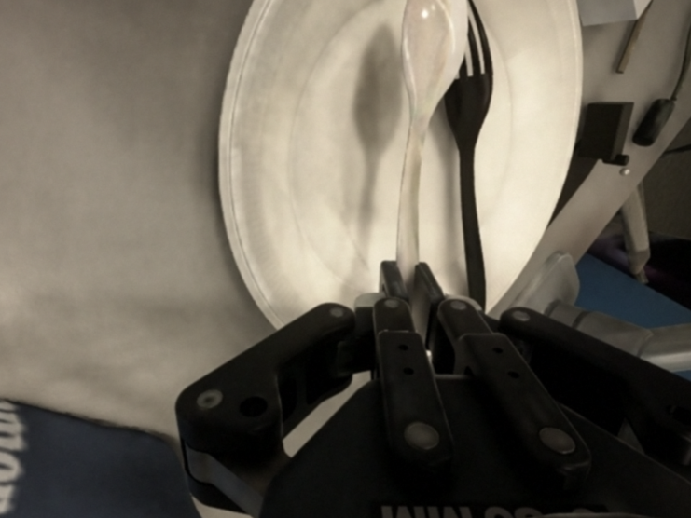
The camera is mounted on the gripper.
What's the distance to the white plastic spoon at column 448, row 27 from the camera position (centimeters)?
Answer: That's 13.3 cm.
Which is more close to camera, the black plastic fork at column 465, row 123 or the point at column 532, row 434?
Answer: I'd say the point at column 532, row 434.
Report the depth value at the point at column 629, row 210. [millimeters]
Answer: It's roughly 618 mm from the lens.
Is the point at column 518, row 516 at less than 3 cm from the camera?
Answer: no
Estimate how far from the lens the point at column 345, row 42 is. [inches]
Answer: Its depth is about 6.4 in.
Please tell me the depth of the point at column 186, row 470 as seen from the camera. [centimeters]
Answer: The depth is 9.0 cm.
